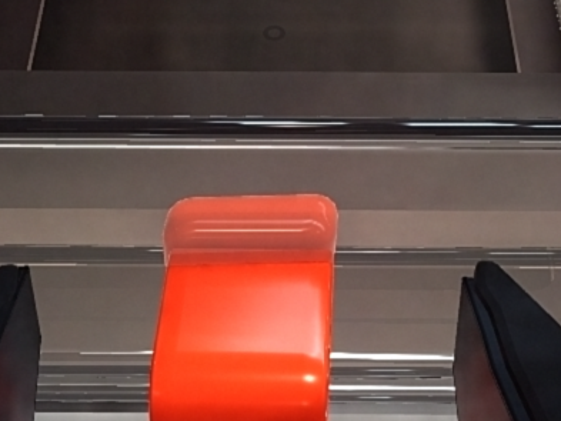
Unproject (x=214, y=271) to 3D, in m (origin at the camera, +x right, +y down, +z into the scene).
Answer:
(-0.006, 0.005, 0.100)

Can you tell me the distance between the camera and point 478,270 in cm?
9.7

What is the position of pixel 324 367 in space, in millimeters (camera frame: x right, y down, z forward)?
(4, 13, 93)

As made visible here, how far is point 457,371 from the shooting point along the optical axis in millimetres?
99

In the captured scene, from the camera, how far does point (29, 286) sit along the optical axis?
0.329ft

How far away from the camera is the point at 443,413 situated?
0.559ft

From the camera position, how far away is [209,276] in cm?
9.9

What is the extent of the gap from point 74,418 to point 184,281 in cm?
8.1

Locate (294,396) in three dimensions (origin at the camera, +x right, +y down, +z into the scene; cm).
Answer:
(0.1, 1.5, 9.3)

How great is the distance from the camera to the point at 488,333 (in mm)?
88

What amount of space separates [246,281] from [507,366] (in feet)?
0.085

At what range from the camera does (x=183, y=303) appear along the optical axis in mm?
98

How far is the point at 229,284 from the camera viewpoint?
3.89 inches

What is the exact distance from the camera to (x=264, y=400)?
0.093m
